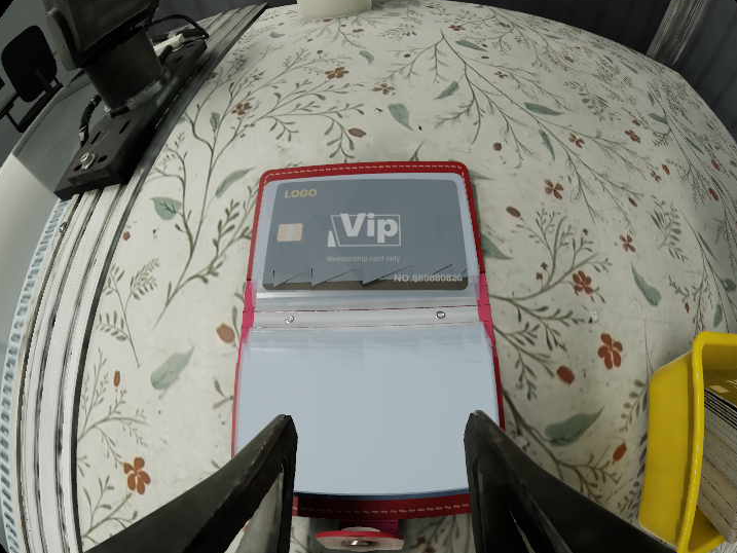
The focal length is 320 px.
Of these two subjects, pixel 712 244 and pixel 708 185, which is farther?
pixel 708 185

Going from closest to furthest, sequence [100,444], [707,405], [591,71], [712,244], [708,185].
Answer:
1. [707,405]
2. [100,444]
3. [712,244]
4. [708,185]
5. [591,71]

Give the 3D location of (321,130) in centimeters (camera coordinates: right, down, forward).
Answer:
(-3.0, -9.1, 18.0)

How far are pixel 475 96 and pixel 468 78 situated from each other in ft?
0.087

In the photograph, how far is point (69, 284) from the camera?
0.145 meters

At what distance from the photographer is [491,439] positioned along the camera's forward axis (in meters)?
0.070

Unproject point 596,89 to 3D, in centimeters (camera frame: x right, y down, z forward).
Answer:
(21.7, -18.0, 20.8)

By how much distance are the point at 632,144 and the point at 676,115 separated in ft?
0.562

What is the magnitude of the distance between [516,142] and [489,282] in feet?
0.337

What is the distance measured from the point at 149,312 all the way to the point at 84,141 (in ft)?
0.733

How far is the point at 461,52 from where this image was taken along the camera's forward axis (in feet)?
0.737

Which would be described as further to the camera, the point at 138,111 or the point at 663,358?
the point at 138,111

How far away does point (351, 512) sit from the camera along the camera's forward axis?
0.296 feet

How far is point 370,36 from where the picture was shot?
0.797 feet

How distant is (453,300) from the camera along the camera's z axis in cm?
12.5

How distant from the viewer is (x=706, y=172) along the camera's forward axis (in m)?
0.166

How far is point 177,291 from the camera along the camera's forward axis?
13.8 centimetres
